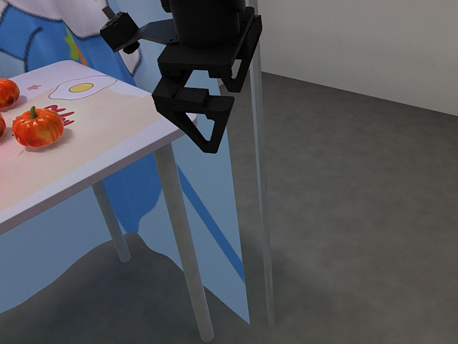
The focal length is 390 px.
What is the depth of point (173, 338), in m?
1.16
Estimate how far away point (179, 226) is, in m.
0.86
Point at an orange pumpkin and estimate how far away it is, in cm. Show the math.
Location: (34, 131)
Edge pixels: (18, 142), (58, 113)
Size in pixels = √((58 − 18)² + (142 − 113)²) = 49 px
True size ≈ 8.2 cm
Depth = focal length × true size ÷ size in pixels = 390 × 8.2 ÷ 49 = 65.3 cm
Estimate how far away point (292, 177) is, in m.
1.73
